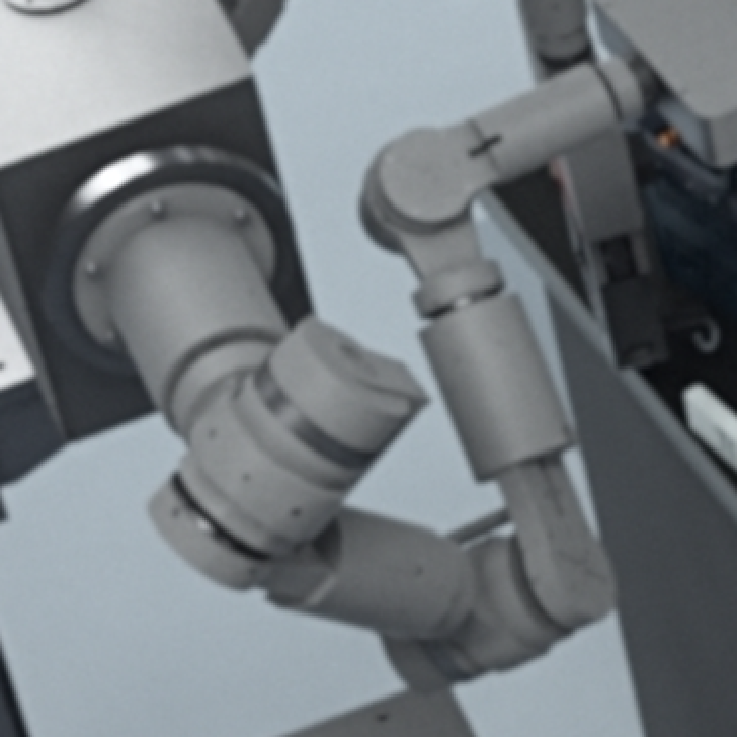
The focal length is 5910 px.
**Question:** Which of the two, the spot at <197, 312> or the spot at <229, 731>, is further from the camera?
**Answer:** spot at <229, 731>

**Question:** Let me know whether the spot at <318, 539> is farther from the camera than 7 m. Write 1 for yes and 0 for no.
**Answer:** 0

**Question:** Say the depth of the spot at <17, 272>. [meters]
**Answer:** 3.75

**Question:** Let me know the depth of the spot at <1, 329>. [meters]
**Answer:** 3.95

**Question:** Can you tell how far the spot at <420, 418> is from the camera? [meters]
**Answer:** 5.52

**Question:** is the spot at <225, 331> closer than 9 m to the camera
Write 1 for yes and 0 for no.
**Answer:** 1

**Question:** Find the real distance, not the image one, between the spot at <1, 329> and the spot at <197, 312>. [meters]
**Answer:** 0.35

